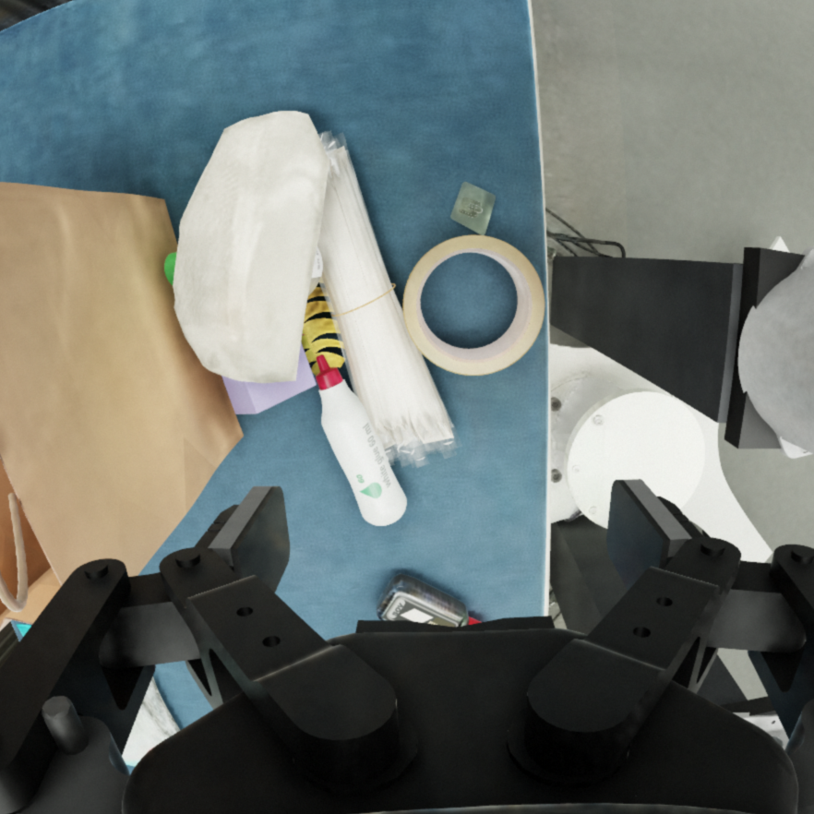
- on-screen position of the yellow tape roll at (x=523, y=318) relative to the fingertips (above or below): above
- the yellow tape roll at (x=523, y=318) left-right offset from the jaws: 2in right
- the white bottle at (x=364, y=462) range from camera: 17in
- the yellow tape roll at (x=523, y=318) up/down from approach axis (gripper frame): 1in up
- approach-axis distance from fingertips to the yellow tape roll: 10in
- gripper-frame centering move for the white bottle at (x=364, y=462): 2in left, 3in down
